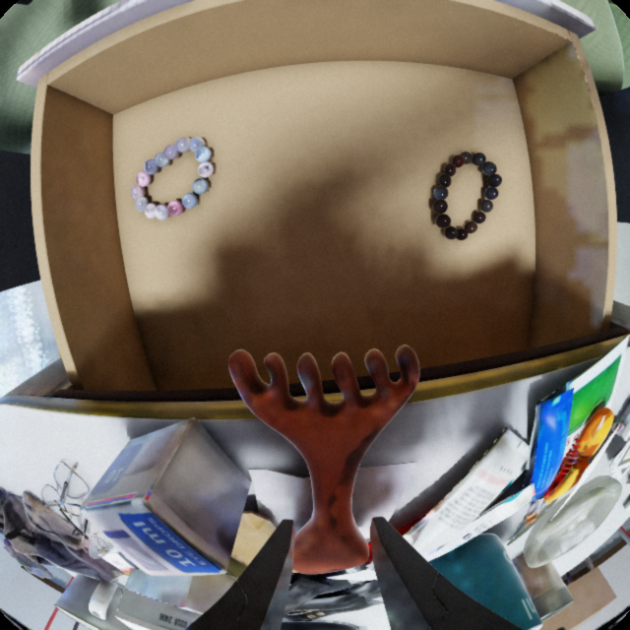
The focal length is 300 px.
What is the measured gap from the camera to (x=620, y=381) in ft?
0.404

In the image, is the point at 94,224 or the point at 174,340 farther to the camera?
the point at 174,340

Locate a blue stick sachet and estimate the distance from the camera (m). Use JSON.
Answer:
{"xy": [553, 448], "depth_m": 0.111}

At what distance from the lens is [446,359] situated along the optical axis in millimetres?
263

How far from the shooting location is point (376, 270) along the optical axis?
240mm

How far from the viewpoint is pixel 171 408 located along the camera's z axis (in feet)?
0.445

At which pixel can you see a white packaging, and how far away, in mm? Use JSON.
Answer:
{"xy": [480, 482], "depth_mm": 120}

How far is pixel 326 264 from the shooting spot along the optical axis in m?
0.239

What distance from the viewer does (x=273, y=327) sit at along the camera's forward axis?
0.254 metres

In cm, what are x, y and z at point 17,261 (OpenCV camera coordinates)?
(-31.2, -5.6, 19.7)

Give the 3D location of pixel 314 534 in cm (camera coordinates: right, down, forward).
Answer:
(0.0, 9.9, 11.0)

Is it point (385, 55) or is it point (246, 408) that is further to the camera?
point (385, 55)

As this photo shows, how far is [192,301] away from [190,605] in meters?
0.235

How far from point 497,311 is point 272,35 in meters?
0.302

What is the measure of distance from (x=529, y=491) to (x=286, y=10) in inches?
13.26

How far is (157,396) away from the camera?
0.147 m

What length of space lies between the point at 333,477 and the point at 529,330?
266 millimetres

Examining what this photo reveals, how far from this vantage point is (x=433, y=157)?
0.213 m

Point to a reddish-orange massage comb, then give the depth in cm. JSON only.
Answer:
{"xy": [336, 459], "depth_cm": 10.6}
